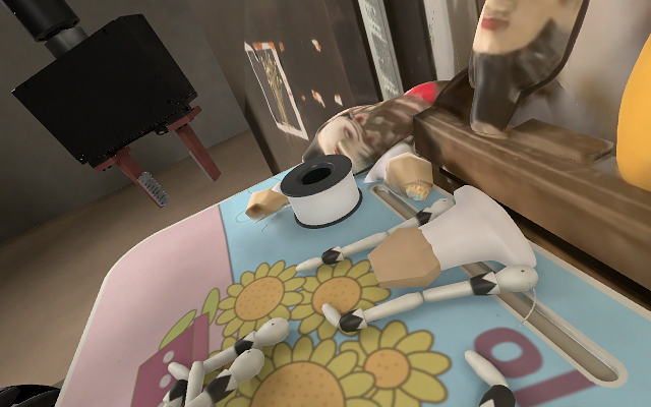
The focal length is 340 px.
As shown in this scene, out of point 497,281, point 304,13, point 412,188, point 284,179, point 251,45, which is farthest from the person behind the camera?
point 251,45

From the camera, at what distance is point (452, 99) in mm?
365

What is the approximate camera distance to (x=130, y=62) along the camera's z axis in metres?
0.31

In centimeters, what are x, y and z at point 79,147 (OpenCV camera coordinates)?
(-25.5, -5.9, 35.4)

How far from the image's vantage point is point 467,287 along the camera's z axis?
236 mm

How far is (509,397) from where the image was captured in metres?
0.17

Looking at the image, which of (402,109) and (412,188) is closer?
(412,188)

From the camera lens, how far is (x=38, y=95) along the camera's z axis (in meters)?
0.33

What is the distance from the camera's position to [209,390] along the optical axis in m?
0.22

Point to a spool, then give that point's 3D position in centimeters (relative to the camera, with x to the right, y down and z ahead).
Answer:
(324,193), at (-0.1, -1.0, 35.6)

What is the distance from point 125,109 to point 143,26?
3.10 inches

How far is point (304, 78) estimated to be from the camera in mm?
663

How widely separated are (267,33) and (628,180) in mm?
636

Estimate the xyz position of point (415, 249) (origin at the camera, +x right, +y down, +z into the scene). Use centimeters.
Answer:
(6.6, 3.4, 24.9)

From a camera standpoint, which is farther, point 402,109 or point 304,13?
point 304,13

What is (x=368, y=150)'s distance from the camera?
1.384ft

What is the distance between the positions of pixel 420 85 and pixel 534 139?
7.41 inches

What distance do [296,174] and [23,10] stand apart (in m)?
0.28
